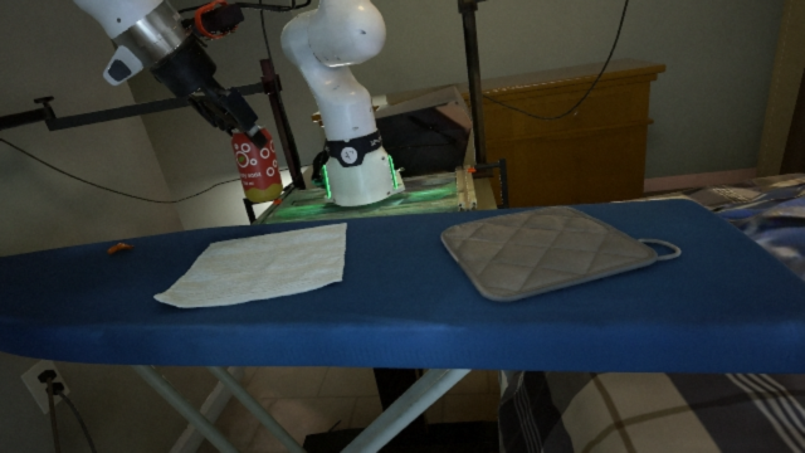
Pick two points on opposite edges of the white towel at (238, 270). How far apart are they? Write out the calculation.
True span ≈ 23.4 cm
Endpoints: (176, 280), (343, 255)
Span in pixels = √((343 − 176)² + (280 − 255)²) = 169 px
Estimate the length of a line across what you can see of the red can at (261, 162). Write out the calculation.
True span ≈ 6.2 cm
Endpoints: (238, 168), (276, 159)
Span in pixels = √((276 − 238)² + (168 − 159)²) = 39 px
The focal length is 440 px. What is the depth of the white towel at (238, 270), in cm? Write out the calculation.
Depth = focal length × true span ÷ span in pixels = 440 × 23.4 ÷ 169 = 60.9 cm
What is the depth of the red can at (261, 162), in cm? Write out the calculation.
Depth = focal length × true span ÷ span in pixels = 440 × 6.2 ÷ 39 = 69.9 cm
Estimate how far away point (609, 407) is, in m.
0.557
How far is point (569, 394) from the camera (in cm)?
62.2
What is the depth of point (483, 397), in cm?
151.6
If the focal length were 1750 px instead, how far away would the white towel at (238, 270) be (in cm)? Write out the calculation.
Depth = focal length × true span ÷ span in pixels = 1750 × 23.4 ÷ 169 = 242.3 cm
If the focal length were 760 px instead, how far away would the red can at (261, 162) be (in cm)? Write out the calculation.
Depth = focal length × true span ÷ span in pixels = 760 × 6.2 ÷ 39 = 120.8 cm
